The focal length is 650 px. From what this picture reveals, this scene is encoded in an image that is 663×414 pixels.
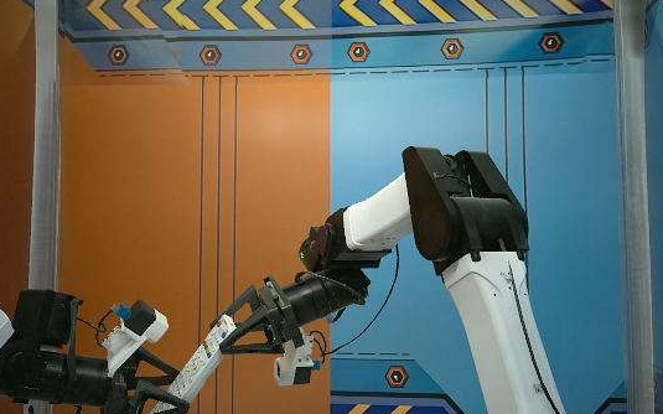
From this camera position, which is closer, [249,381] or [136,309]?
[136,309]

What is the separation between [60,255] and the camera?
1414 mm

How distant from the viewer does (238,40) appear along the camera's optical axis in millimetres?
1409

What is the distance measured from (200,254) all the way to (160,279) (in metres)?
0.101

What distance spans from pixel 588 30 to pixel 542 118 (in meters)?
0.204

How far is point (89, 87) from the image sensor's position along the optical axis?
56.33 inches

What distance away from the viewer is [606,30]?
1319 millimetres

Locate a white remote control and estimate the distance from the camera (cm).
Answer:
[224, 327], 84.6 cm

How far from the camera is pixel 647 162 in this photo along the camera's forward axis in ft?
4.041

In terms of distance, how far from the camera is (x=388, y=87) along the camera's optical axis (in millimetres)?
1364

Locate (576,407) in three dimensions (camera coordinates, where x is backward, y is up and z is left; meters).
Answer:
(-1.262, -0.389, -0.477)

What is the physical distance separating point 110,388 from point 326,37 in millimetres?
881

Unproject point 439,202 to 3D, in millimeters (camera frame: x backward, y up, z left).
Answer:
(-603, 4, -100)

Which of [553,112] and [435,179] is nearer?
[435,179]

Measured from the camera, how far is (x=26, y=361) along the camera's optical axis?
714 millimetres

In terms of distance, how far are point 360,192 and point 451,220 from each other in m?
0.766

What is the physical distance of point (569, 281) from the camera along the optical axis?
50.58 inches
